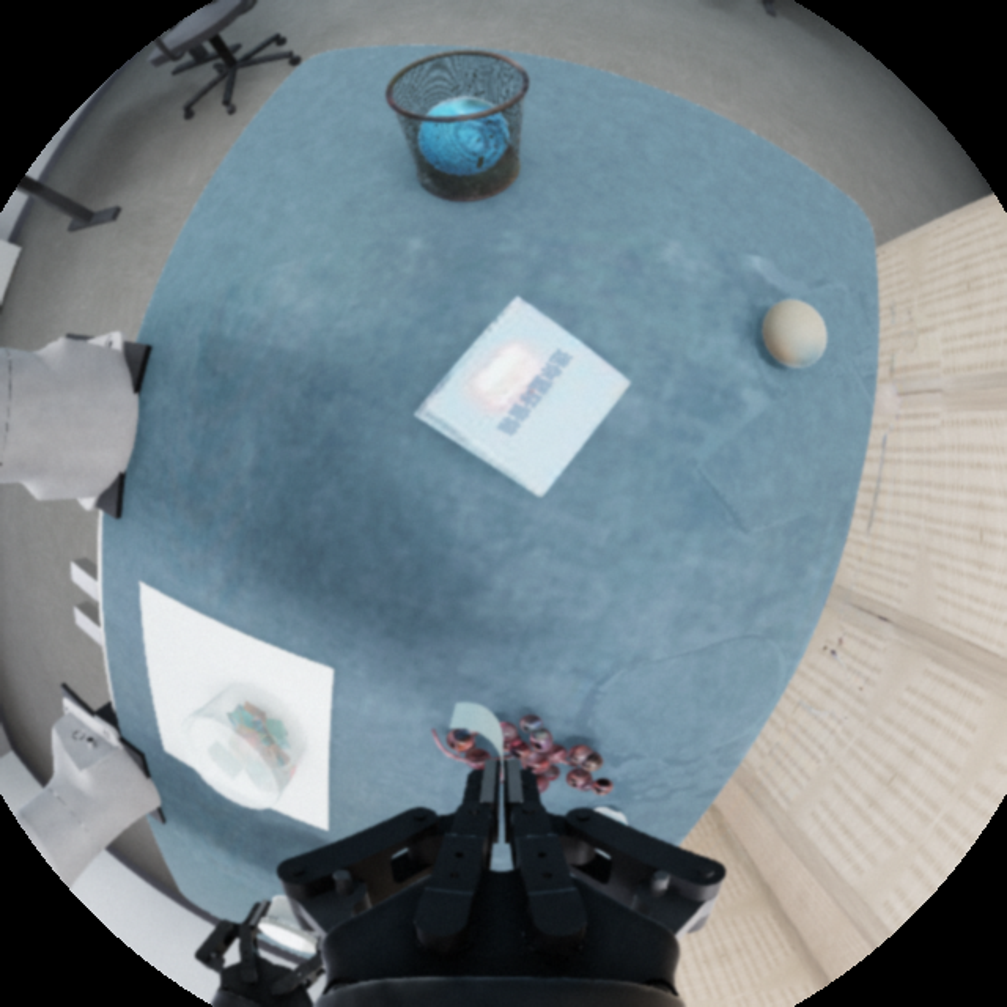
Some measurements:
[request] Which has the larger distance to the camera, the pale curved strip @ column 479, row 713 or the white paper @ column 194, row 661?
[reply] the white paper
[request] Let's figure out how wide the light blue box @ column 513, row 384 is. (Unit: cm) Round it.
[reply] 7 cm
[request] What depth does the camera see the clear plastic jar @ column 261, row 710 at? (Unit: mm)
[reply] 257 mm
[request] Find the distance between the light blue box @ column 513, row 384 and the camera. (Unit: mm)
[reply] 182 mm
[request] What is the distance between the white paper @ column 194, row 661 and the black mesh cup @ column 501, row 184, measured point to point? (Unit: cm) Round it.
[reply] 49 cm
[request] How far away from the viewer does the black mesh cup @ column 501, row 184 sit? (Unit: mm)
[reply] 236 mm
